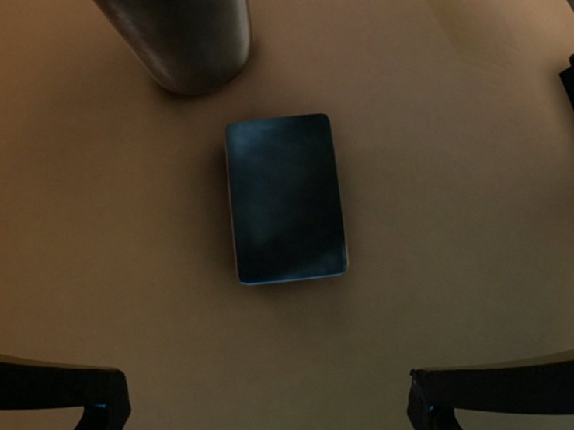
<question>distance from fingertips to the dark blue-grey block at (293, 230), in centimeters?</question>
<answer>Approx. 8.9 cm.</answer>
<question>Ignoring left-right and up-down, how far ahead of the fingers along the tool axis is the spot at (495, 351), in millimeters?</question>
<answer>Approx. 105 mm.</answer>
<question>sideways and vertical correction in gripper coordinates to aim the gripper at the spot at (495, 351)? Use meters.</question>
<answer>0.155 m right; 0.043 m down.</answer>
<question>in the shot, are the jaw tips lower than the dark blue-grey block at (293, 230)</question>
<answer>Yes.</answer>
